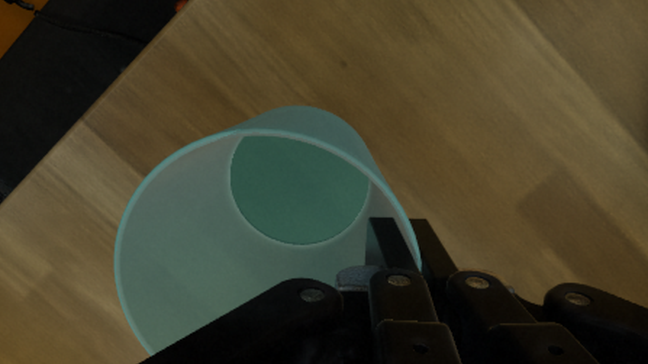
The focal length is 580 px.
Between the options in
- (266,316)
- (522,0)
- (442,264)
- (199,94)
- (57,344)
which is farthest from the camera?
(57,344)

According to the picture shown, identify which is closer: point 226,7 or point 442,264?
point 442,264

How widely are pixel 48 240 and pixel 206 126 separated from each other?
94 millimetres

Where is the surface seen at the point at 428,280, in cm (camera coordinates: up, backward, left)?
(-2.2, -13.5, -2.4)

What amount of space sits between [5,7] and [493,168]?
966 mm

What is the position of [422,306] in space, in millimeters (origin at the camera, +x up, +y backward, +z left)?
(-23, -109, -18)

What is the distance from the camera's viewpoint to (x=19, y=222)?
26.5 centimetres

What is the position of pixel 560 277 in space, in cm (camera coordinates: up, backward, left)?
(-4.2, -25.7, -10.3)

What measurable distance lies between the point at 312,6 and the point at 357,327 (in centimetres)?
14.8

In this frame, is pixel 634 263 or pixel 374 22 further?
pixel 634 263

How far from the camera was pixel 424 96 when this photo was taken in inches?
9.24

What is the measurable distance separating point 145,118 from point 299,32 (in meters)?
0.075

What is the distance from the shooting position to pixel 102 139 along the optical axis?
0.250 meters

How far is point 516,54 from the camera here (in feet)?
0.744

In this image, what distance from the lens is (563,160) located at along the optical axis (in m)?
0.240

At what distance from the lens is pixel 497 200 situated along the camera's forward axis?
24.7 cm

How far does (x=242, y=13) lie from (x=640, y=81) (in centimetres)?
15.8

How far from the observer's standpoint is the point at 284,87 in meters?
0.237

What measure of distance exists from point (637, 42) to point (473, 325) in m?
0.168

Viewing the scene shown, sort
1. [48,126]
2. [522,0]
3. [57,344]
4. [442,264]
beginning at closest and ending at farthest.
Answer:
[442,264], [522,0], [57,344], [48,126]

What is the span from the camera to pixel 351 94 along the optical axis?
0.775 feet

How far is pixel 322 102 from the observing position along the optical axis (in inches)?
9.37

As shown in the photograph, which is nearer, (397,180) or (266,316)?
(266,316)
